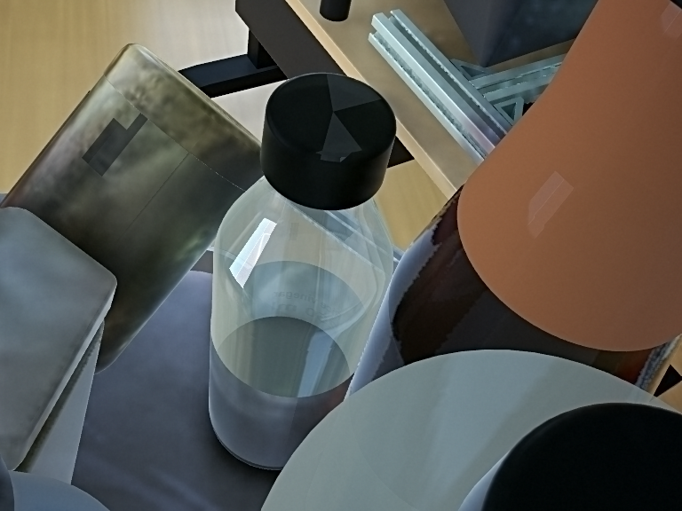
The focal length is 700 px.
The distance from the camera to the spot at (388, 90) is 738 millimeters.
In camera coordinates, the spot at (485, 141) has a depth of 671 millimeters.
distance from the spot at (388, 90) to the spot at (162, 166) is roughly 578 millimeters
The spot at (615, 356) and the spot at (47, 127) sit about 1686 millimeters from each other.
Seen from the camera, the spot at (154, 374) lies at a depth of 285 millimeters.
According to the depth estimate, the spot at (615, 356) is 115 millimeters from the camera.
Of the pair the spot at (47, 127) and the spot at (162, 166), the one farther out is the spot at (47, 127).
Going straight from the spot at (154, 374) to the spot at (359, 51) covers 564 millimeters.
